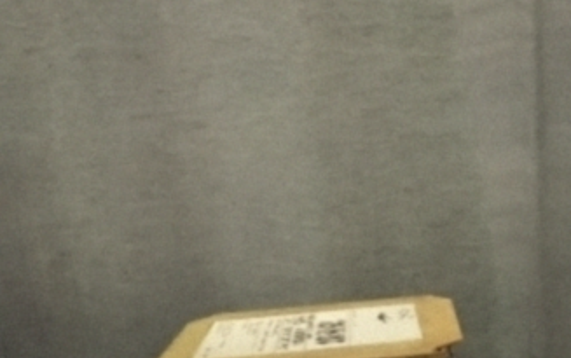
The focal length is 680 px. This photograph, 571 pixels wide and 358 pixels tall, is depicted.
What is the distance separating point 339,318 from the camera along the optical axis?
669 mm

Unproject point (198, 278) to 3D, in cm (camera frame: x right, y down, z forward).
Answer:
(-12.9, 15.5, 108.4)

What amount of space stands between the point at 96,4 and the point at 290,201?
38.2 cm

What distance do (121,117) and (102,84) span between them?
0.052m

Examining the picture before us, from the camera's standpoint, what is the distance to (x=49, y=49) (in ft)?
3.632

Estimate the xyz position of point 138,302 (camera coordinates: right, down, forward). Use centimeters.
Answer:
(-21.6, 19.1, 108.5)

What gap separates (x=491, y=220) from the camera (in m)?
0.939

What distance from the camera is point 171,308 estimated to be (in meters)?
1.086

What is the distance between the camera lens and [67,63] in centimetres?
109.1

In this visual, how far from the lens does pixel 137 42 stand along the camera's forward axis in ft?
3.496

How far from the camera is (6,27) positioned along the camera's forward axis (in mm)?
1138

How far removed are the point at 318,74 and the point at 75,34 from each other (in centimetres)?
35.5

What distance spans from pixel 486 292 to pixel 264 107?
41.6 cm

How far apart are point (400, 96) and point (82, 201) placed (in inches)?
19.86

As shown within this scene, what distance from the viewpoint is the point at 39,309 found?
1.164m

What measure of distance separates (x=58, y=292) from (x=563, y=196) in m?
0.796

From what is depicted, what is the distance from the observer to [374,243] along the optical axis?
973mm

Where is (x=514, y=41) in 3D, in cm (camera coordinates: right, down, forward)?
(31.4, -19.2, 91.6)
